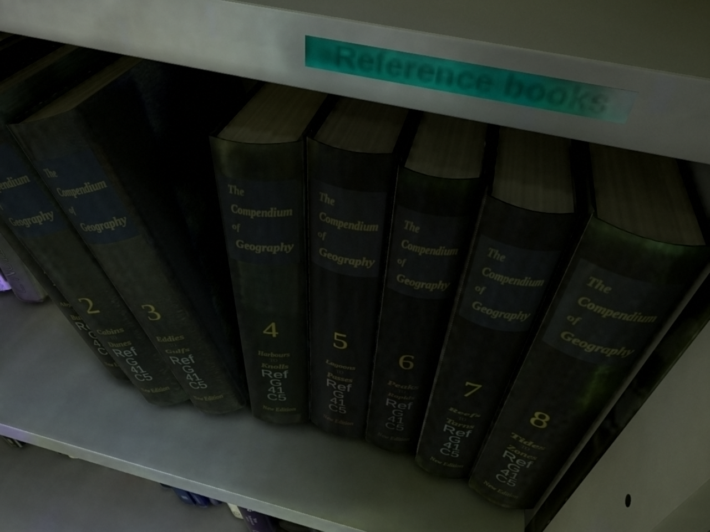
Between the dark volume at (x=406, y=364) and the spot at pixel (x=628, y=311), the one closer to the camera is the spot at pixel (x=628, y=311).
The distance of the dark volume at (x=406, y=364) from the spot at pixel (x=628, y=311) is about 15.7 cm.
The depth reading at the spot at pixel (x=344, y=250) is 33.2 cm.
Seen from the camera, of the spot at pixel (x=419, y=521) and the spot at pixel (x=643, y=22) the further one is the spot at pixel (x=419, y=521).
